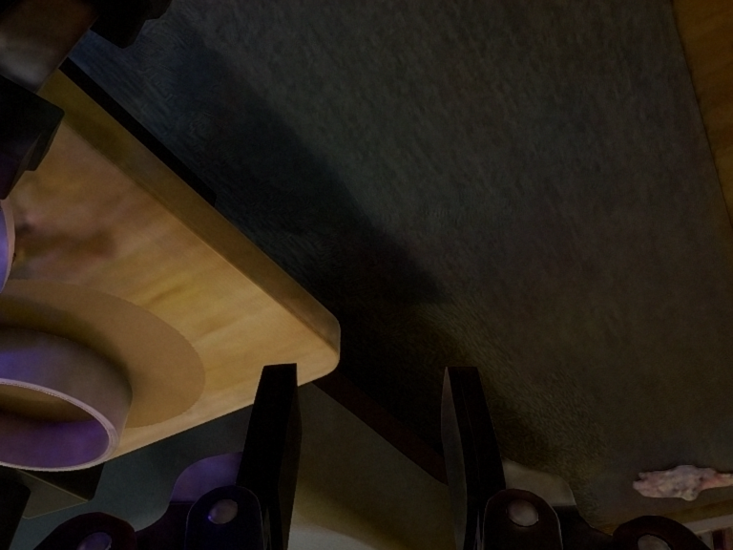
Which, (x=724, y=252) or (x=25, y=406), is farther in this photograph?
(x=724, y=252)

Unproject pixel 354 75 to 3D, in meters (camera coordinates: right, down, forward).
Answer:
(-0.020, -0.339, 1.022)

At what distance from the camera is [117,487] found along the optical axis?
122.8cm

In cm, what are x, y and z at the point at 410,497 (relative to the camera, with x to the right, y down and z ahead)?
(9.8, 49.2, 133.0)

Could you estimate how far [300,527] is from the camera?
1072 mm

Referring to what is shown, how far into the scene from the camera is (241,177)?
1177 millimetres

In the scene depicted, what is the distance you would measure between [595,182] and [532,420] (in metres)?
0.94

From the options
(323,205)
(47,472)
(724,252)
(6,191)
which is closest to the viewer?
(6,191)

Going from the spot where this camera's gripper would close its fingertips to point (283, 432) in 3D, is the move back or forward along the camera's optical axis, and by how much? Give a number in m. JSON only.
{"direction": "back", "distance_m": 0.026}

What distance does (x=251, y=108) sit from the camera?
1.07m

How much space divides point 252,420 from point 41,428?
0.25m

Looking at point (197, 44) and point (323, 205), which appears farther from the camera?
point (323, 205)

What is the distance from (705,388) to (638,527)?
193.9cm

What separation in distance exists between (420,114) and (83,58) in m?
0.58

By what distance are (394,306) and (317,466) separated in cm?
50.8

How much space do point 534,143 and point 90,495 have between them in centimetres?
98.4

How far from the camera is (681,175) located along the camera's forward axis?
118.4 centimetres

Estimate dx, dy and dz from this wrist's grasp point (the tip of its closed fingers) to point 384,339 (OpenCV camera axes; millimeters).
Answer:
(45, 139, 1426)

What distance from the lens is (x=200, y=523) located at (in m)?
0.09

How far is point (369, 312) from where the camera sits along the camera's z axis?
1.49m

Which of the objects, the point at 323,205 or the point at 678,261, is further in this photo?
the point at 678,261

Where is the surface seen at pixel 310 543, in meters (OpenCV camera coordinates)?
(-0.108, 0.518, 1.156)

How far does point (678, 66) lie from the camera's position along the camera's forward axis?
101.5 centimetres

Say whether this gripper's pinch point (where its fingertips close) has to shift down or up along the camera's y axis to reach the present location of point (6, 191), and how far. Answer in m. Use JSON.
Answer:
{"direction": "up", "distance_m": 0.050}

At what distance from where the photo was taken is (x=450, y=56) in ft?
3.28

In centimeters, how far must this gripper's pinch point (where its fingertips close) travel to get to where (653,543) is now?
6.7

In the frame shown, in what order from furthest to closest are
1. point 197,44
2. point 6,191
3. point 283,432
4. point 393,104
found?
point 393,104 → point 197,44 → point 6,191 → point 283,432
